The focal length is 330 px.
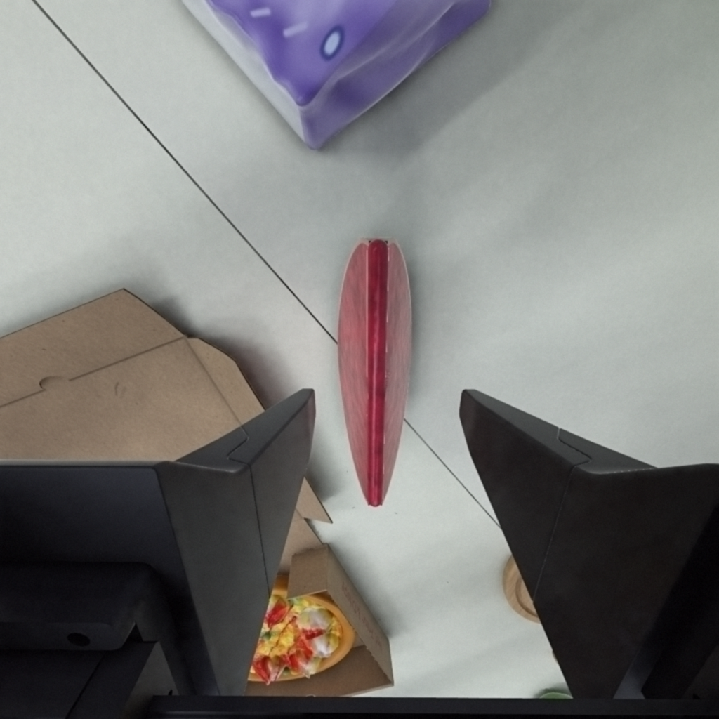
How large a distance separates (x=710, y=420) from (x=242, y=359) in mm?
352

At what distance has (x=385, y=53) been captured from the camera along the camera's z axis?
0.125 meters

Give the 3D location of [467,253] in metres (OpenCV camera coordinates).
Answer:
(0.062, -0.061, 0.188)

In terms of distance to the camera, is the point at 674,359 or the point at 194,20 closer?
the point at 194,20

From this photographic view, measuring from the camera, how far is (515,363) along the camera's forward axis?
222 millimetres

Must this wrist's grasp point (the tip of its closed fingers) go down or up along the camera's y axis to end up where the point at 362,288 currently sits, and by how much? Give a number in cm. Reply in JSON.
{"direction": "up", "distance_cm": 4.7}

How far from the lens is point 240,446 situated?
67 millimetres

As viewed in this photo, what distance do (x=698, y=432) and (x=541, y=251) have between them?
21.4 centimetres

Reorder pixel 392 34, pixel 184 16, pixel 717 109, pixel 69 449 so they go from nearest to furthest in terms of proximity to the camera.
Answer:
1. pixel 392 34
2. pixel 184 16
3. pixel 717 109
4. pixel 69 449

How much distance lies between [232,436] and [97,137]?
0.175 m

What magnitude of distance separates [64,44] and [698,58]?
0.938 feet

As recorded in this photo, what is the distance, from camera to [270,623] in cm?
28.4

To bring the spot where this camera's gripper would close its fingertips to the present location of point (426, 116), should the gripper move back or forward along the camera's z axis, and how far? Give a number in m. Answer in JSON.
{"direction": "forward", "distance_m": 0.046}

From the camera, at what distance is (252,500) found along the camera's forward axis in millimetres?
62

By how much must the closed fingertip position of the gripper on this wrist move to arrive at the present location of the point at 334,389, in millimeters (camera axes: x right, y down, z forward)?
(-26, 5, 110)

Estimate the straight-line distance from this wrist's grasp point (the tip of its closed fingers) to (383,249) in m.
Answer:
0.061

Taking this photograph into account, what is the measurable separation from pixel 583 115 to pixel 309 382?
206 millimetres

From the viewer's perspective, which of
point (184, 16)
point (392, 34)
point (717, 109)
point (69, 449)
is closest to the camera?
point (392, 34)

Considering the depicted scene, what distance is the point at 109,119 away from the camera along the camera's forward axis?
152 millimetres

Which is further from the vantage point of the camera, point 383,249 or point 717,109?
point 717,109

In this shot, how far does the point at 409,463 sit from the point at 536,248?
0.562 feet

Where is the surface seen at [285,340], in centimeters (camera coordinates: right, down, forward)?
(-4.6, -1.2, 20.5)

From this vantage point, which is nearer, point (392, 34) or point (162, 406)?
point (392, 34)

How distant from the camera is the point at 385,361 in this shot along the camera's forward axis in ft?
0.492

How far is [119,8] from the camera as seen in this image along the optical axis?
0.448ft

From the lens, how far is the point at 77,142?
0.155 m

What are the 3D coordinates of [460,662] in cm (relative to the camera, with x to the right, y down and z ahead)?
(12.3, 36.9, 40.2)
